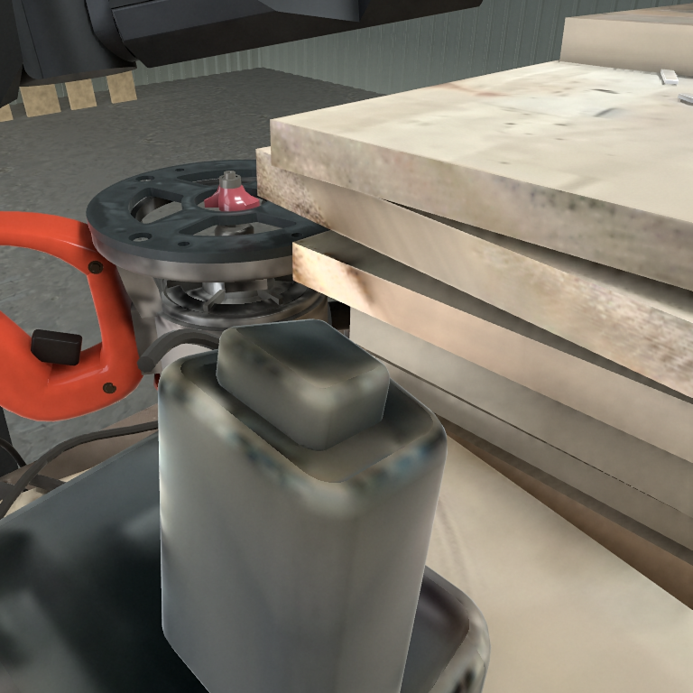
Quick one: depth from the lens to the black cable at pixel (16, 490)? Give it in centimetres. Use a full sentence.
From the viewpoint of this photo, the black cable at pixel (16, 490) is 22.3 centimetres away.
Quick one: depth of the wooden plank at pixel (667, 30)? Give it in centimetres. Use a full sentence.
From the viewpoint of this photo, the wooden plank at pixel (667, 30) is 37.0 centimetres away.
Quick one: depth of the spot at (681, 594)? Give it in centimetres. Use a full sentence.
From the viewpoint of this photo, the spot at (681, 594) is 24.0 centimetres away.
